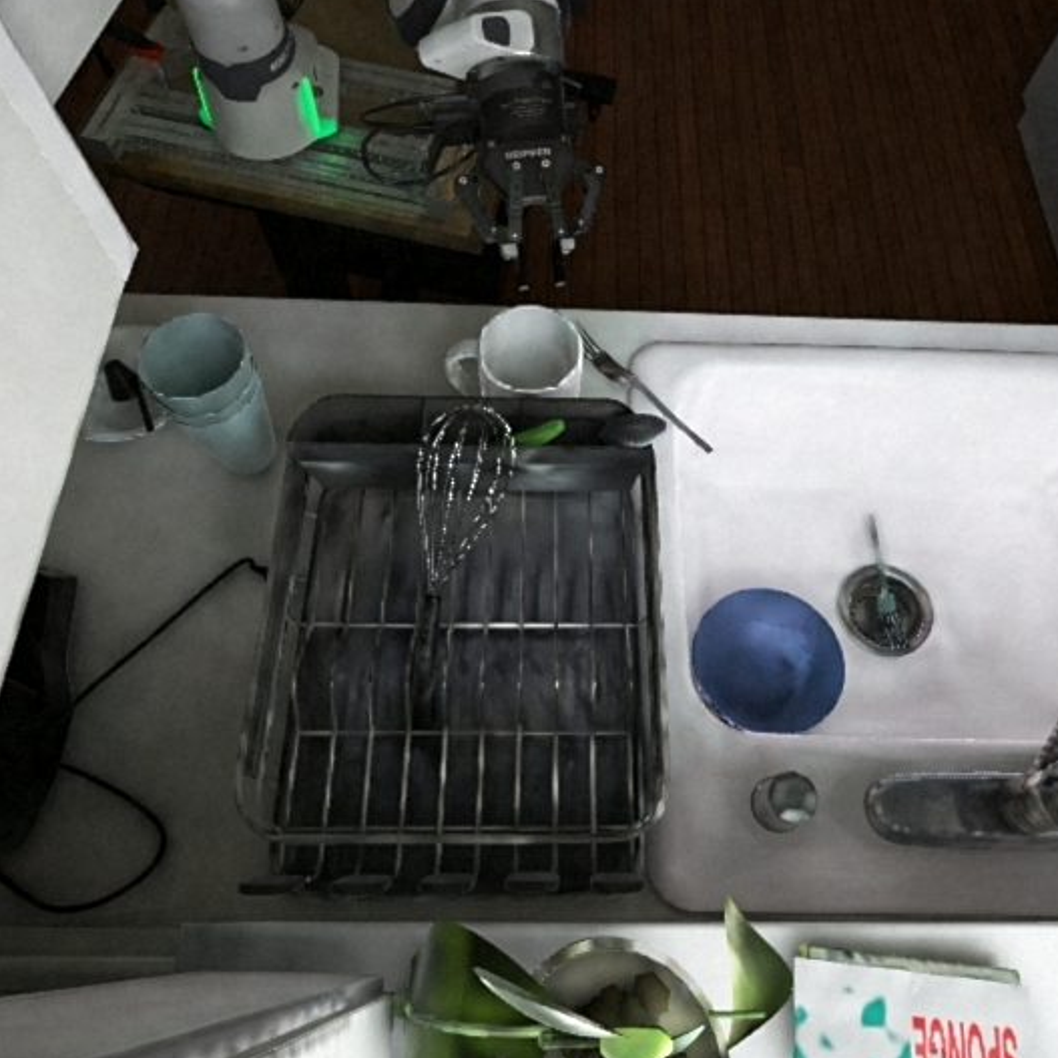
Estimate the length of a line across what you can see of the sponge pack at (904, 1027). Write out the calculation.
Physical span ~ 11.9 cm
Edges: (795, 1014), (1035, 1044)
Span in the image = sqrt((1035 - 795)**2 + (1044 - 1014)**2) = 242 px
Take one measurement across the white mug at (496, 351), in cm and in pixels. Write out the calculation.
Physical span ~ 12.4 cm
Edges: (449, 351), (581, 351)
Span in the image = 581 - 449 = 132 px
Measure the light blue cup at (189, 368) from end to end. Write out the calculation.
Physical span ~ 9.1 cm
Edges: (159, 399), (234, 324)
Span in the image = sqrt((234 - 159)**2 + (399 - 324)**2) = 106 px
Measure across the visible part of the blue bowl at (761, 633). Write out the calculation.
Physical span ~ 15.9 cm
Edges: (693, 661), (845, 661)
Span in the image = 845 - 693 = 152 px
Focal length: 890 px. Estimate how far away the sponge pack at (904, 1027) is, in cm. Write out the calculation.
Depth = focal length * physical span / span in the image = 890 * 11.9 / 242 = 43.8 cm
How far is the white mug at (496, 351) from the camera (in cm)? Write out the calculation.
Depth = focal length * physical span / span in the image = 890 * 12.4 / 132 = 83.6 cm
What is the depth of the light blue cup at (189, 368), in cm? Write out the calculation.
Depth = focal length * physical span / span in the image = 890 * 9.1 / 106 = 76.4 cm
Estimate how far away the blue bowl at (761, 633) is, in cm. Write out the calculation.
Depth = focal length * physical span / span in the image = 890 * 15.9 / 152 = 93.1 cm
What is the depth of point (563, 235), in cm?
77.2
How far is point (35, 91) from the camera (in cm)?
33.9
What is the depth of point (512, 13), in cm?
71.8
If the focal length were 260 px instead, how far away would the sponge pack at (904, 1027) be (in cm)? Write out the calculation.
Depth = focal length * physical span / span in the image = 260 * 11.9 / 242 = 12.8 cm
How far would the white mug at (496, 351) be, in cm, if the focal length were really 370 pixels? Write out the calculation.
Depth = focal length * physical span / span in the image = 370 * 12.4 / 132 = 34.8 cm
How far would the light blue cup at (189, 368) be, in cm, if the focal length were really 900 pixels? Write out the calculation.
Depth = focal length * physical span / span in the image = 900 * 9.1 / 106 = 77.3 cm
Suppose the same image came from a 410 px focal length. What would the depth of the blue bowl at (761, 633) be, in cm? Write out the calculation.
Depth = focal length * physical span / span in the image = 410 * 15.9 / 152 = 42.9 cm
